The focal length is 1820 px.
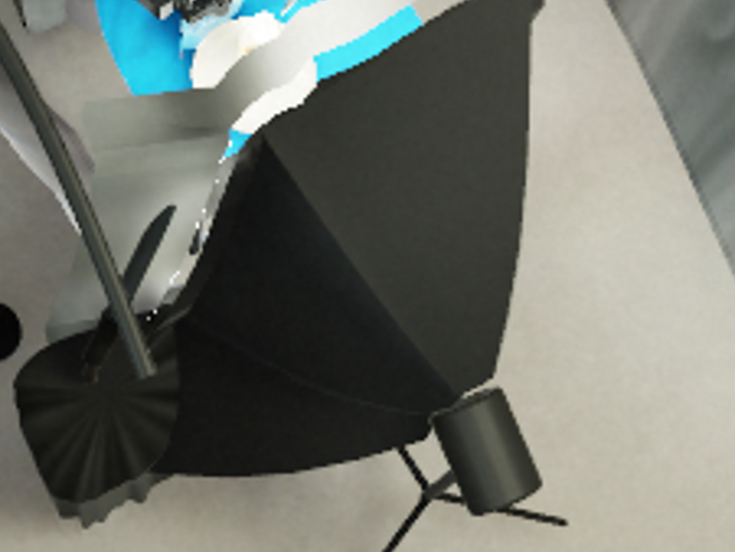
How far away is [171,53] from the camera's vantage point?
2924 mm

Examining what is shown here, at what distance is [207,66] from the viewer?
2.922 meters

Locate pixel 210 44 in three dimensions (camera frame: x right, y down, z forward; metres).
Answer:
(-0.253, -0.375, 2.923)

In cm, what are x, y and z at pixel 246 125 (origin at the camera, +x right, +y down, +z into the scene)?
(-19.4, -24.1, 290.5)

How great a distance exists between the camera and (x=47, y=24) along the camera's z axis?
3670 mm

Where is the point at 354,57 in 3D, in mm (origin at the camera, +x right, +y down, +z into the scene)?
(-21, -357, 2957)

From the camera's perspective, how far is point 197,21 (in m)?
2.742

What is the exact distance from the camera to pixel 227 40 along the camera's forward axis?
9.629 ft

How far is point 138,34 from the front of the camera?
292.6 centimetres

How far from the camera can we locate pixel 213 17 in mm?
2874

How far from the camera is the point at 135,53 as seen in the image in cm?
291.8

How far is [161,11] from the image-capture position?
8.768 feet
